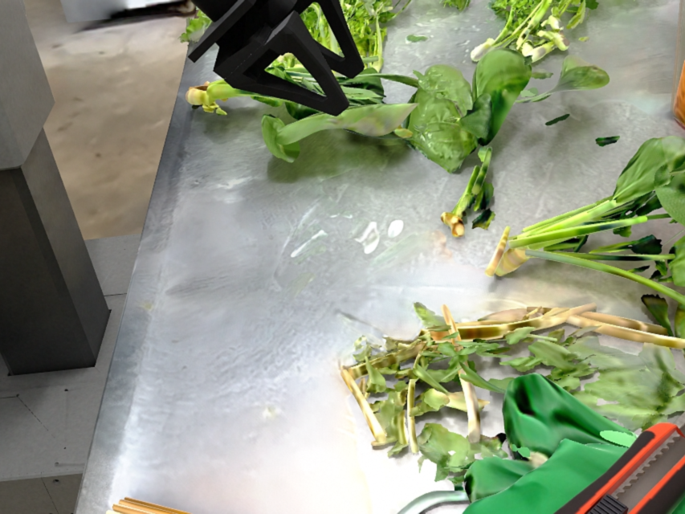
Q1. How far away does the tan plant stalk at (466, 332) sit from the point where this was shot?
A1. The depth is 0.594 meters.

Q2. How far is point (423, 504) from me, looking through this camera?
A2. I'd say 0.505 meters.

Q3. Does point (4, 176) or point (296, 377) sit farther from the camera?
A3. Point (4, 176) is deeper.

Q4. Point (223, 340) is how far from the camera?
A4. 0.644 meters or so.

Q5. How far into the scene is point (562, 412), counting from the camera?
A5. Roughly 0.528 meters.

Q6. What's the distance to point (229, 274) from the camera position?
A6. About 0.705 meters from the camera.

